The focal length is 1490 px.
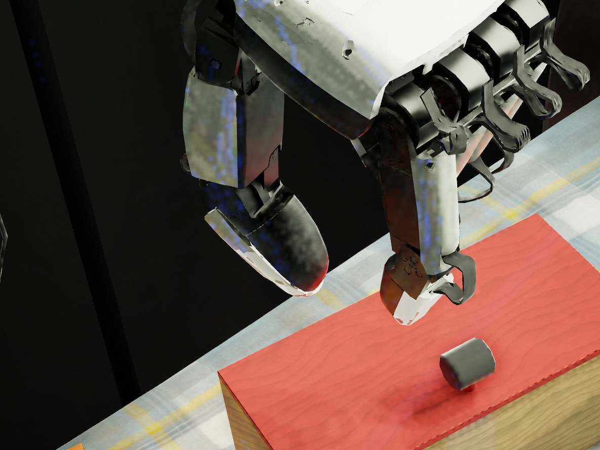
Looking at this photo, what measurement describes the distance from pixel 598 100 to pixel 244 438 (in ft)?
1.05

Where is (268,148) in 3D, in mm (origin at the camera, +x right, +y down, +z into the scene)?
(-12, -29, 559)

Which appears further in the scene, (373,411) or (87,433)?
(87,433)

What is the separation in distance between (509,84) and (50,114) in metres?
0.44

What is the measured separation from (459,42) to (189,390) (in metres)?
0.28

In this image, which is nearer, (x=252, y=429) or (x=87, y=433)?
(x=252, y=429)

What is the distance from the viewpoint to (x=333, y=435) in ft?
1.96

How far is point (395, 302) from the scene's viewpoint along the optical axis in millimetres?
541

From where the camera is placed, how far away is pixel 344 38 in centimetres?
47.5

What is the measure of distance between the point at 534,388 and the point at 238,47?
19.3 cm

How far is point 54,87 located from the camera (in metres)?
0.89

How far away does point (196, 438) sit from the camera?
69.3 cm

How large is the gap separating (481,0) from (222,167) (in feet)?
0.38

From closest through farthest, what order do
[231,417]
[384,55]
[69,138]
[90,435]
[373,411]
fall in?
1. [384,55]
2. [373,411]
3. [231,417]
4. [90,435]
5. [69,138]

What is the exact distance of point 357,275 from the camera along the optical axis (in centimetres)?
75.6

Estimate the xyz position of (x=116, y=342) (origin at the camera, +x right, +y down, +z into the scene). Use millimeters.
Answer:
(-127, 82, 1036)

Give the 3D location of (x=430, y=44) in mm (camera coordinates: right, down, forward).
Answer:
(42, -58, 477)

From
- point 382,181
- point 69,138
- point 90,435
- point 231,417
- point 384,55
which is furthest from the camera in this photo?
point 69,138

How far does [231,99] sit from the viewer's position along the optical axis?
53.2 centimetres

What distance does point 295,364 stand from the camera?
2.055 feet

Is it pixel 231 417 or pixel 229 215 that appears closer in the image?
pixel 229 215

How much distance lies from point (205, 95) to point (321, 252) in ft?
0.26

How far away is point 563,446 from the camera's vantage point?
25.61 inches
